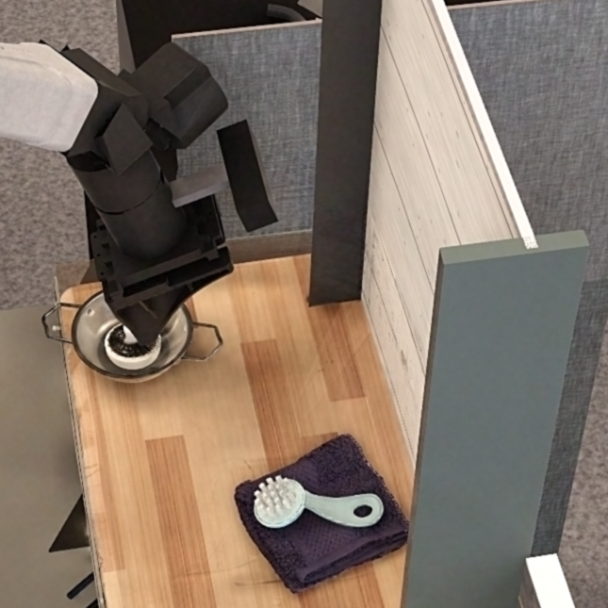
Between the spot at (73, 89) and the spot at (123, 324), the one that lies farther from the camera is the spot at (123, 324).
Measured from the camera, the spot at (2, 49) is 125 centimeters away.
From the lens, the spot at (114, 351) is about 154 centimeters away.
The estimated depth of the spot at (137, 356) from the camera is 154 centimeters.
